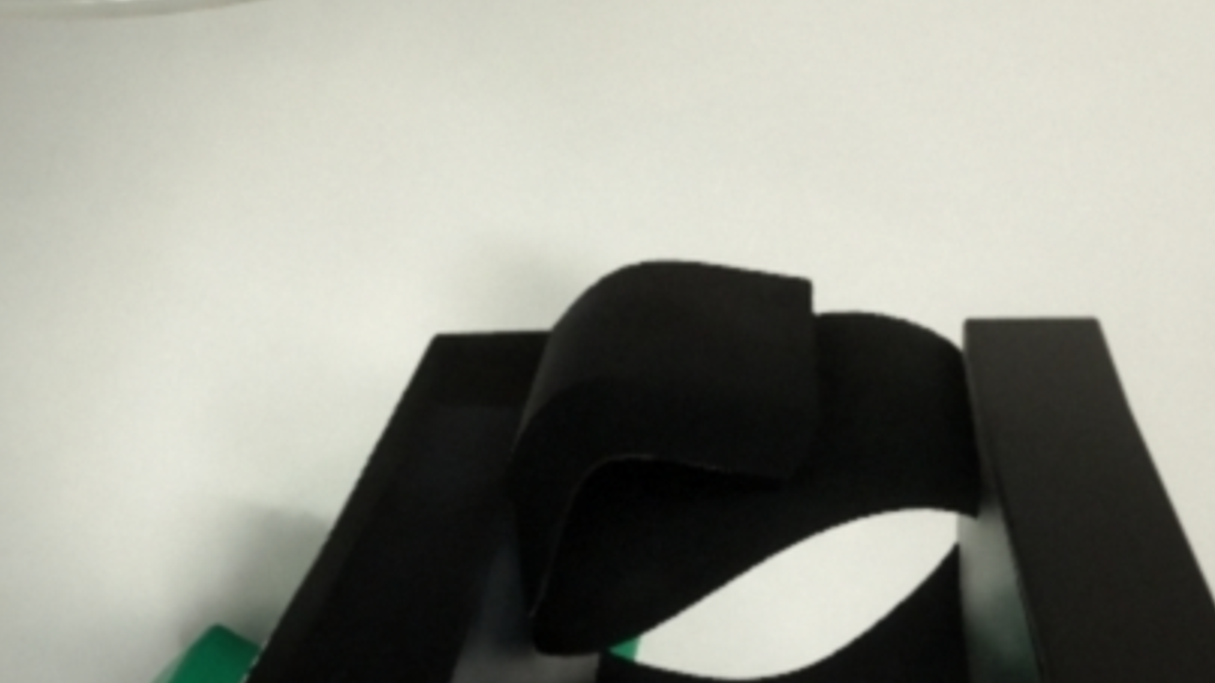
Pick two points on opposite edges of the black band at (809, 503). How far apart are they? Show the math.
Real span ≈ 2.0 cm
Opposite edges: (515, 503), (979, 503)
Span in the image = 979 - 515 = 464 px
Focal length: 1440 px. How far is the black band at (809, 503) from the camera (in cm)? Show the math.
Distance = focal length * real span / span in the image = 1440 * 2.0 / 464 = 6.2 cm
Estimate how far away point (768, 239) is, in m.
0.164
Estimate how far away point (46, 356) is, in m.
0.171
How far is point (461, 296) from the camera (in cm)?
16.7
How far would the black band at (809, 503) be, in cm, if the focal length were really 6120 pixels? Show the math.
Distance = focal length * real span / span in the image = 6120 * 2.0 / 464 = 26.4 cm
